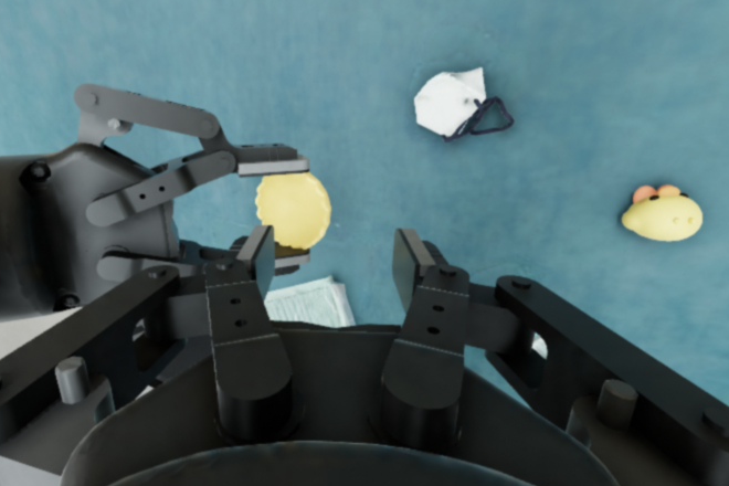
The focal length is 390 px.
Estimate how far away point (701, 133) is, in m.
0.231
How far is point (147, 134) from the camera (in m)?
0.416
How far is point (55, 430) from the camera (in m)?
0.069
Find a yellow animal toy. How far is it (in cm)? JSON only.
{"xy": [664, 204], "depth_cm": 23.0}
